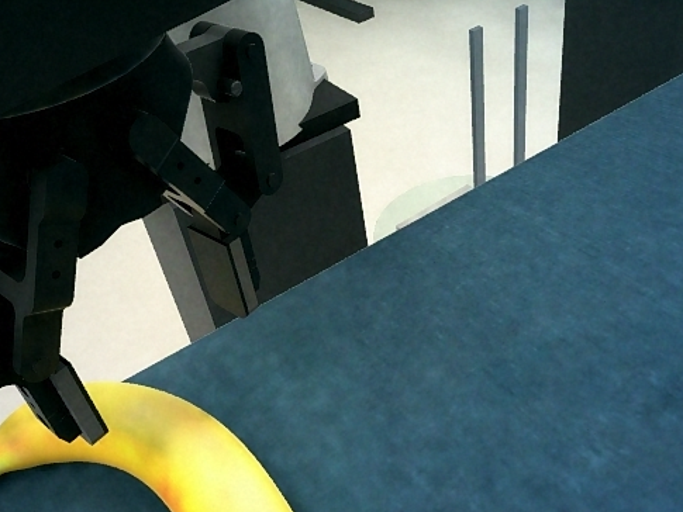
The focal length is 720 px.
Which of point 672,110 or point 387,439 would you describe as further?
point 672,110

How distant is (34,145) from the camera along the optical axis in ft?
0.62

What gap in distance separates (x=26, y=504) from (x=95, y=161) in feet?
0.60

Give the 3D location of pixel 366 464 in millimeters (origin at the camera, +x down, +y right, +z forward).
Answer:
(87, 11, 302)

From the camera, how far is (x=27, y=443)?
0.31m

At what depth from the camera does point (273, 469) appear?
30.6 cm

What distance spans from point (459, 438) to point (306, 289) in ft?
0.41

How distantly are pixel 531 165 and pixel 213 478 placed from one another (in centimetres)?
28.4

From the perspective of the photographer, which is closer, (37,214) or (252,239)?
(37,214)

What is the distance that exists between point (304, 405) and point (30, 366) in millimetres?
146

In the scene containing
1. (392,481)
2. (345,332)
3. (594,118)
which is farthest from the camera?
(594,118)

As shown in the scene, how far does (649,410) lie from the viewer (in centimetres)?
30.2

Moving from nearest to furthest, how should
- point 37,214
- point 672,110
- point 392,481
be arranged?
point 37,214
point 392,481
point 672,110

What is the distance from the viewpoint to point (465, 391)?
1.061 ft

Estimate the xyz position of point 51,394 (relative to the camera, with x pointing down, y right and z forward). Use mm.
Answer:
(43, -90, 225)

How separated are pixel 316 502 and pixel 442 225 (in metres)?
0.18

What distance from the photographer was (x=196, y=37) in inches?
9.19

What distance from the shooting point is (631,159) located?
441 millimetres

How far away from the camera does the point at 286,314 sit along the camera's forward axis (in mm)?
378

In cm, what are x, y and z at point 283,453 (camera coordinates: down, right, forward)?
(8.5, -2.5, 31.2)

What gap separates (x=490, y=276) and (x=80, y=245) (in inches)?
9.01

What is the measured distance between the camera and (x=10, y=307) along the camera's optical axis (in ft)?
0.72

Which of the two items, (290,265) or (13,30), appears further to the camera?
(290,265)
